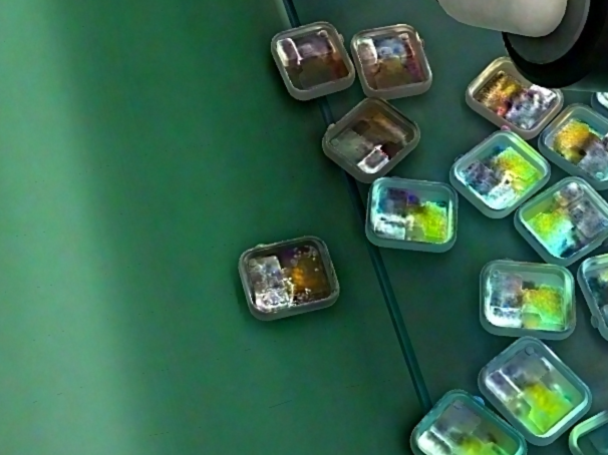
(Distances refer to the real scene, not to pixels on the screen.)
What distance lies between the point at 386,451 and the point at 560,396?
0.081 meters

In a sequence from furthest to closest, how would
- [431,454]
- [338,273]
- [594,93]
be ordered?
[594,93]
[338,273]
[431,454]

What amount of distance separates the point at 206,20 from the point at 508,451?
11.26 inches

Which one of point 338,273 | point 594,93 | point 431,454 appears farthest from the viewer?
point 594,93

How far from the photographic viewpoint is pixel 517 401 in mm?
531

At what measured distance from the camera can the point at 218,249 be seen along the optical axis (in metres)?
0.574

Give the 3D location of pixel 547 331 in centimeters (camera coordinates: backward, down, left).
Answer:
(-54.1, 4.7, -11.1)

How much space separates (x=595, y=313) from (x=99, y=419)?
232 mm

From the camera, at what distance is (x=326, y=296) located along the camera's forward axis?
558 millimetres

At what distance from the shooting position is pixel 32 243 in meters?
0.574

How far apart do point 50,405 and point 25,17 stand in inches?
9.12

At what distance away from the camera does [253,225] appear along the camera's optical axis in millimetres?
581

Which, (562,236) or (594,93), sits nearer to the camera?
(562,236)

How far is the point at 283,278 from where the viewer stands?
0.559m

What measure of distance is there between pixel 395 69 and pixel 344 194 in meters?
0.079

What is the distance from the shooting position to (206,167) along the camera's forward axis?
59.8 cm

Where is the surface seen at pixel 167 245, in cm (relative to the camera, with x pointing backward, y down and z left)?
(-57.5, 0.9, 6.7)

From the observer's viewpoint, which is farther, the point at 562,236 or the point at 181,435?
the point at 562,236

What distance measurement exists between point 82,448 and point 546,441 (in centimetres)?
20.3

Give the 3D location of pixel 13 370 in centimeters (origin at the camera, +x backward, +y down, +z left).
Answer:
(-54.1, 6.6, 13.4)

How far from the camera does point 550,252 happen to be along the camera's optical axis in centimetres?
56.4

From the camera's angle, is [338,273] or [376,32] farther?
[376,32]

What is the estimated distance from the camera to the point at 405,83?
61.7cm
